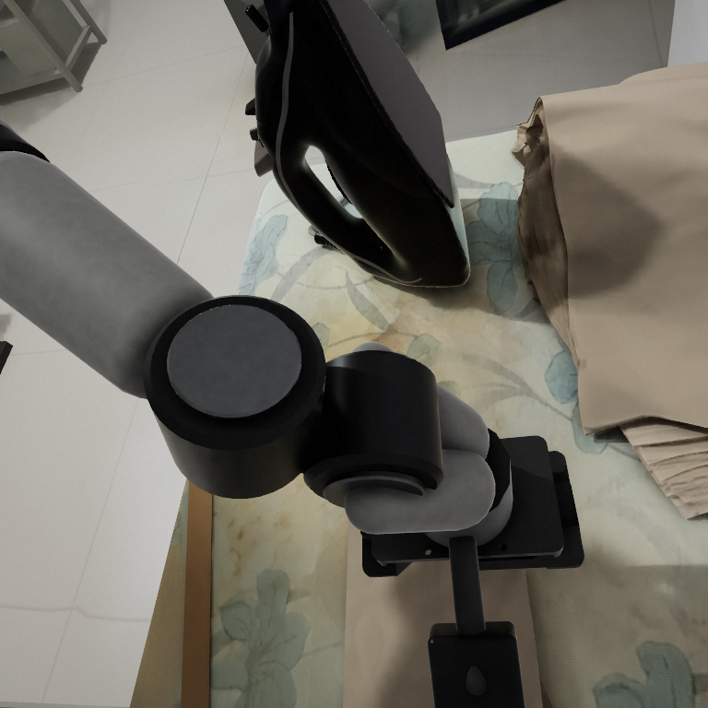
1. In this picture, how far from the camera is the black iron at pixel (348, 91)?
40.7 centimeters
2. How distant is the spot at pixel (488, 171) from the black iron at pixel (348, 91)?
28.5 centimeters
3. Tell me the distance from the viewpoint to the spot at pixel (154, 681).
48.3 centimeters
4. Which of the spot at pixel (692, 382) and the spot at pixel (503, 263) is the camera farther from?
the spot at pixel (503, 263)
5. Need to know how much deeper the spot at pixel (474, 123) is than the spot at pixel (488, 171).
137.7 centimeters
6. Quick one: depth of the brown wooden ruler at pixel (194, 650)?
48.3 centimeters
